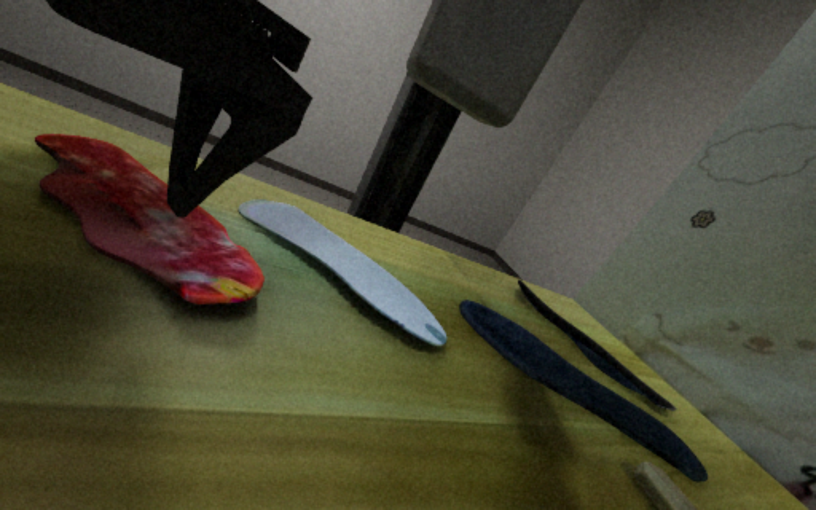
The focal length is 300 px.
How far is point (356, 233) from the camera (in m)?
0.370
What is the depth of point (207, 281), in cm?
17.3
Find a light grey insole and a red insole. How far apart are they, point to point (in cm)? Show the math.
Light grey insole: pixel (337, 249), depth ≈ 28.7 cm
Red insole: pixel (142, 222), depth ≈ 19.9 cm
Difference in the image plane ≈ 11.0 cm
Depth difference = 28.7 − 19.9 = 8.8 cm
Distance = √(difference in the image plane² + depth difference²) = √(11.0² + 8.8²) = 14.1 cm
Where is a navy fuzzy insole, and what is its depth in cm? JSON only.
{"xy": [670, 447], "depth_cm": 27.4}
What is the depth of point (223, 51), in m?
0.095
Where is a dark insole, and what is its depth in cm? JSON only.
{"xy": [601, 360], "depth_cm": 37.4}
